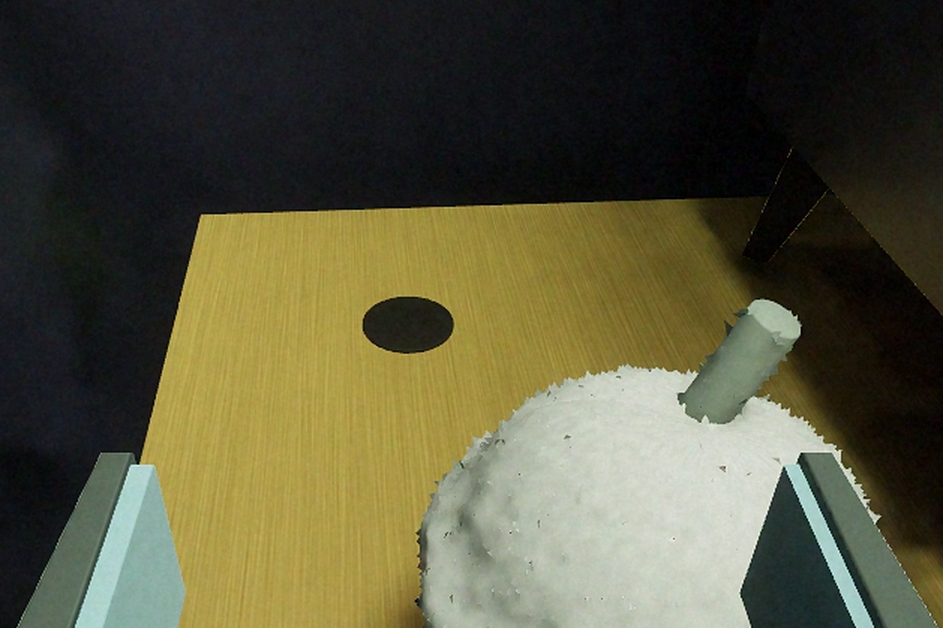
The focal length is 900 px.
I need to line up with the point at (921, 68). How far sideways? 22.1 centimetres right
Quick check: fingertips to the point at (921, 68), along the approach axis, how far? 30.0 centimetres
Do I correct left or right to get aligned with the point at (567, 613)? right
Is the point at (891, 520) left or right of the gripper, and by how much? 22.8 centimetres right
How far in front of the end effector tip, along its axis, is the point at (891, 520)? 20.8 centimetres
